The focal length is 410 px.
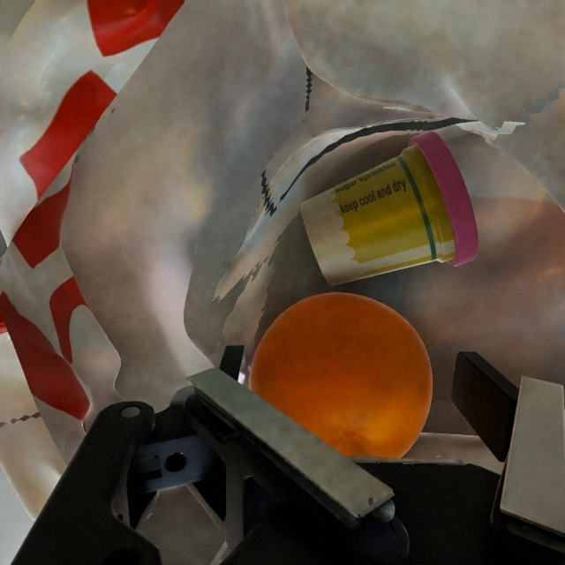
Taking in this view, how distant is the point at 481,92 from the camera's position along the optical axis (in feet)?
0.392

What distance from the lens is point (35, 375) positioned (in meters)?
0.123

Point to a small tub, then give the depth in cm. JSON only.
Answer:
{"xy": [355, 218], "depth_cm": 14.7}

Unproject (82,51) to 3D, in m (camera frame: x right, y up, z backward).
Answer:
(-0.049, 0.057, -0.101)

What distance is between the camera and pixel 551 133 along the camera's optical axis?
103mm

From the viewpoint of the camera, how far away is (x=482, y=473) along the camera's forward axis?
0.091m

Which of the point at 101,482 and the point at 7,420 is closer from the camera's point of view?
the point at 101,482

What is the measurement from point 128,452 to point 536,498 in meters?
0.080

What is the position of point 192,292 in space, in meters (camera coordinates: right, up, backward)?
(-0.037, -0.004, -0.167)

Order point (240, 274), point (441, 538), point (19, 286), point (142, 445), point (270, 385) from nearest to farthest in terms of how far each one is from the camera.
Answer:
point (441, 538) < point (142, 445) < point (19, 286) < point (270, 385) < point (240, 274)

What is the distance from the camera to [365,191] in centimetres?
14.8

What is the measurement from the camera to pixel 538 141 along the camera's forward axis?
10.6 centimetres

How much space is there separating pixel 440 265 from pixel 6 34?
21.2cm

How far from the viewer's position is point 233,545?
9.5cm

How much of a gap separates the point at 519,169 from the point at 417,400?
0.385ft

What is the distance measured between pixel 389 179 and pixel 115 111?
12.1cm

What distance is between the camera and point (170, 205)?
0.597 ft

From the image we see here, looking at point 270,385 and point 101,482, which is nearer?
point 101,482
